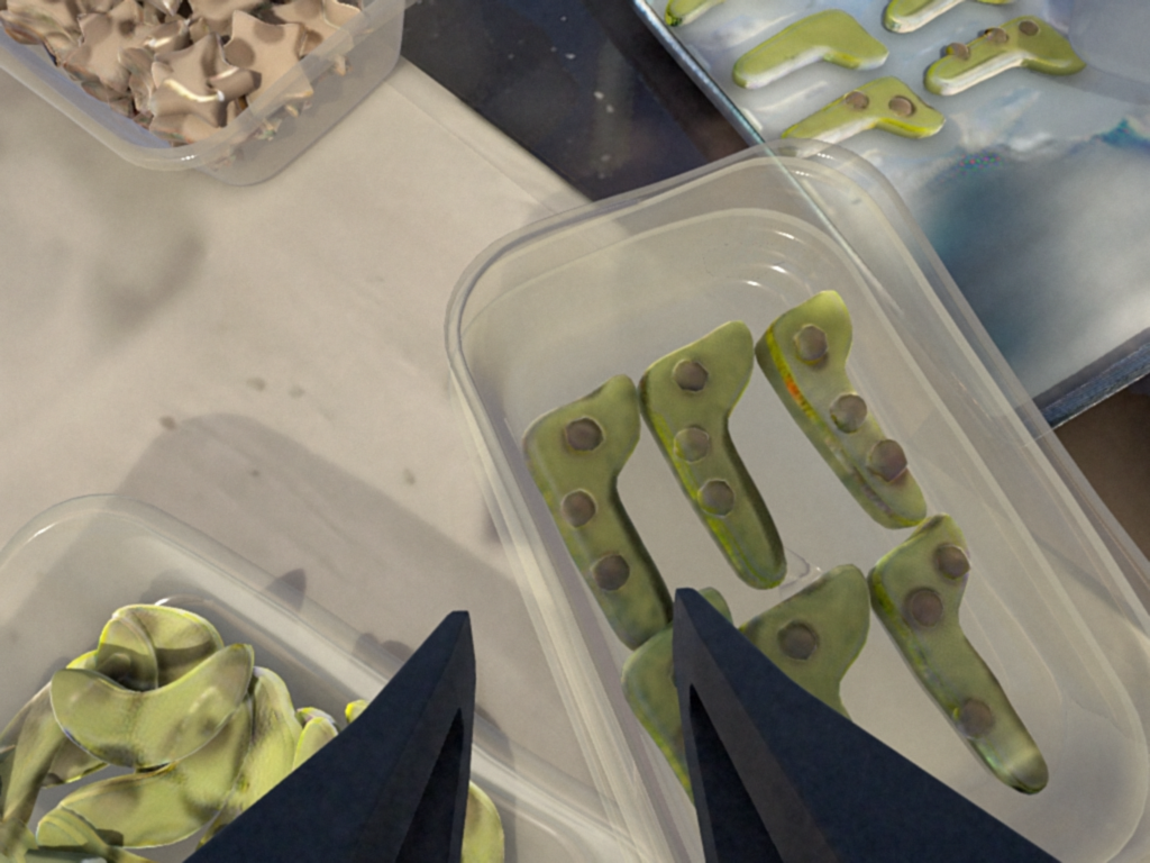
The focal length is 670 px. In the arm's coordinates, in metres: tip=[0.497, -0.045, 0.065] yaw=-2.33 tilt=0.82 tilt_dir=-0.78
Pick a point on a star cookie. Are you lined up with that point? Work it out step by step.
Star cookie: at (211, 75)
Going straight down, the gripper lands at: (570, 635)
Offset right in the picture: about -0.117 m
Offset up in the picture: about 0.192 m
Picture right, in the arm's axes = (cos(yaw), sin(yaw)) = (cos(-2.33), sin(-2.33)) = (-0.688, -0.725)
Picture up, in the arm's axes = (-sin(yaw), cos(yaw)) = (0.725, -0.688)
Move = offset right * picture right + offset up * picture up = -0.117 * (-0.688, -0.725) + 0.192 * (0.725, -0.688) = (0.220, -0.047) m
Target = tip + move = (0.497, -0.045) + (0.220, -0.047) = (0.717, -0.092) m
Length of the move = sqrt(0.220^2 + (-0.047)^2) = 0.225 m
Lined up (within 0.02 m)? 0.225 >= 0.02, so no
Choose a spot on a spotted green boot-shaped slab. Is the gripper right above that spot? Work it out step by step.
Spotted green boot-shaped slab: at (693, 408)
Going straight down, the gripper lands at: (570, 635)
Offset right in the picture: about 0.035 m
Offset up in the picture: about 0.058 m
Picture right, in the arm's axes = (cos(yaw), sin(yaw)) = (cos(-2.33), sin(-2.33)) = (-0.688, -0.725)
Picture up, in the arm's axes = (-sin(yaw), cos(yaw)) = (0.725, -0.688)
Move = offset right * picture right + offset up * picture up = 0.035 * (-0.688, -0.725) + 0.058 * (0.725, -0.688) = (0.018, -0.065) m
Target = tip + move = (0.497, -0.045) + (0.018, -0.065) = (0.515, -0.110) m
Length of the move = sqrt(0.018^2 + (-0.065)^2) = 0.067 m
Lined up (within 0.02 m)? 0.067 >= 0.02, so no
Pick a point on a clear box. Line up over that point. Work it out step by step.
Clear box: at (326, 74)
Going straight down, the gripper lands at: (570, 635)
Offset right in the picture: about -0.078 m
Offset up in the picture: about 0.194 m
Picture right, in the arm's axes = (cos(yaw), sin(yaw)) = (cos(-2.33), sin(-2.33)) = (-0.688, -0.725)
Picture up, in the arm's axes = (-sin(yaw), cos(yaw)) = (0.725, -0.688)
Move = offset right * picture right + offset up * picture up = -0.078 * (-0.688, -0.725) + 0.194 * (0.725, -0.688) = (0.194, -0.077) m
Target = tip + move = (0.497, -0.045) + (0.194, -0.077) = (0.691, -0.122) m
Length of the move = sqrt(0.194^2 + (-0.077)^2) = 0.209 m
Lined up before moving (within 0.02 m)? 0.209 >= 0.02, so no
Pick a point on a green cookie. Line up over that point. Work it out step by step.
Green cookie: at (959, 62)
Going straight down, the gripper lands at: (570, 635)
Offset right in the picture: about 0.180 m
Offset up in the picture: about 0.239 m
Picture right, in the arm's axes = (cos(yaw), sin(yaw)) = (cos(-2.33), sin(-2.33)) = (-0.688, -0.725)
Picture up, in the arm's axes = (-sin(yaw), cos(yaw)) = (0.725, -0.688)
Move = offset right * picture right + offset up * picture up = 0.180 * (-0.688, -0.725) + 0.239 * (0.725, -0.688) = (0.049, -0.295) m
Target = tip + move = (0.497, -0.045) + (0.049, -0.295) = (0.546, -0.340) m
Length of the move = sqrt(0.049^2 + (-0.295)^2) = 0.299 m
Lined up before moving (within 0.02 m)? 0.299 >= 0.02, so no
